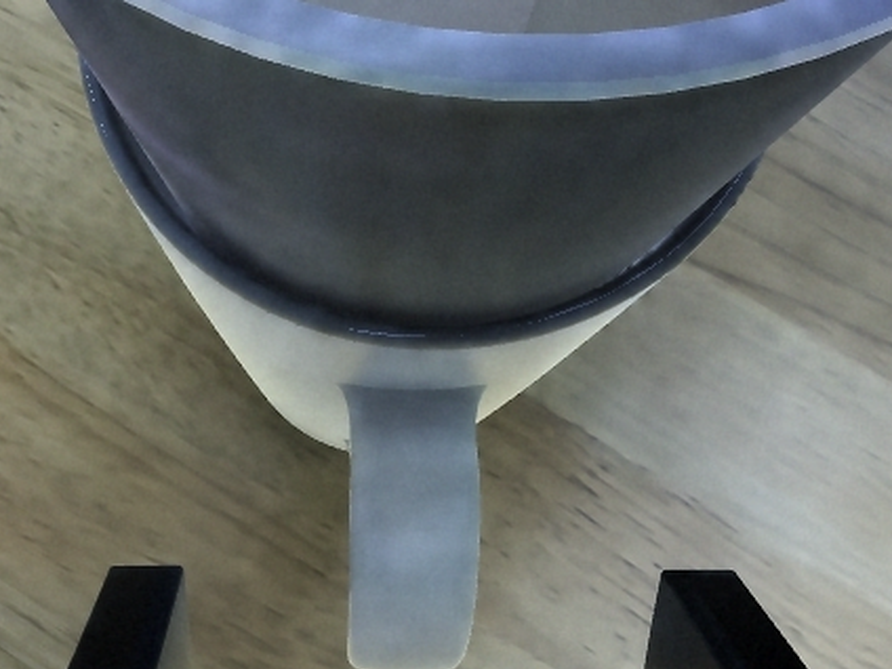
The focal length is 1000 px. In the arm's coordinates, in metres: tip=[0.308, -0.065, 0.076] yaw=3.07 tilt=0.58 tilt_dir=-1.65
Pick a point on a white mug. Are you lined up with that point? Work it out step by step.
White mug: at (426, 556)
Where the gripper would land: (397, 634)
Gap right in the image ~ 0.003 m
Gap up in the image ~ 0.010 m
Image right, in the arm's axes = (cos(yaw), sin(yaw)) = (cos(3.07), sin(3.07)) = (-0.997, 0.072)
Image up, in the arm's axes = (-sin(yaw), cos(yaw)) = (-0.072, -0.997)
Move = gap right * image right + gap up * image up = 0.003 * (-0.997, 0.072) + 0.010 * (-0.072, -0.997) = (-0.004, -0.010) m
Goal = tip + move = (0.308, -0.065) + (-0.004, -0.010) = (0.304, -0.075) m
Length of the move = sqrt((-0.004)**2 + (-0.010)**2) = 0.011 m
Lined up (within 0.02 m)? 0.011 < 0.02, so yes
